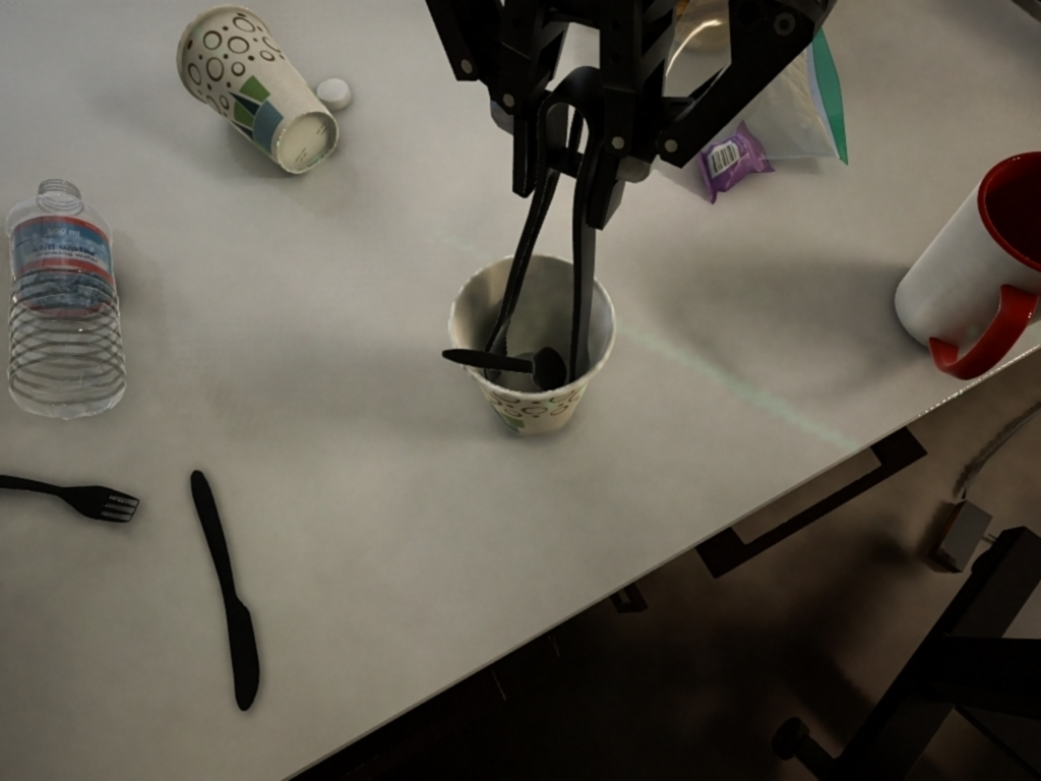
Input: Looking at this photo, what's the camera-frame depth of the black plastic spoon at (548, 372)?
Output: 15.5 inches
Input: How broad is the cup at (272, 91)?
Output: 2.8 inches
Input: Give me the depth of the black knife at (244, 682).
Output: 13.8 inches
